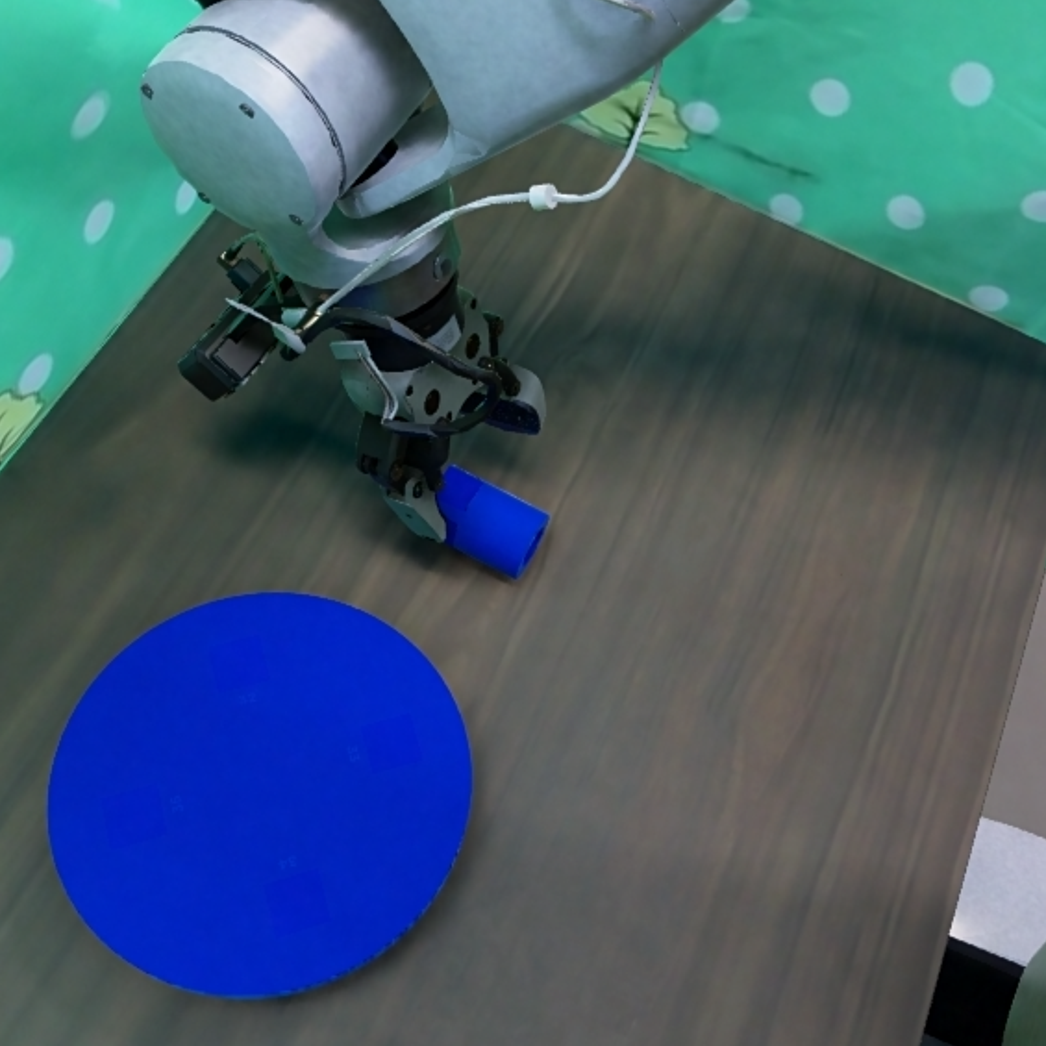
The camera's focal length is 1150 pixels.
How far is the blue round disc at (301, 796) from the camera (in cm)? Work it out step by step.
Physical size ≈ 20.0 cm
Opposite edges: (48, 796), (469, 796)
Size in the image = 469 - 48 = 421 px
Depth = focal length × physical size / size in the image = 1150 × 20.0 / 421 = 54.6 cm
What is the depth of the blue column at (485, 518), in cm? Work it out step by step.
Physical size ≈ 4.3 cm
Opposite edges: (467, 555), (501, 488)
Size in the image = √((501 - 467)² + (555 - 488)²) = 75 px
Depth = focal length × physical size / size in the image = 1150 × 4.3 / 75 = 65.9 cm
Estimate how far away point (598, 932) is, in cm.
61.0
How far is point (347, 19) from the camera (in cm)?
41.2
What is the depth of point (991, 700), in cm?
70.9
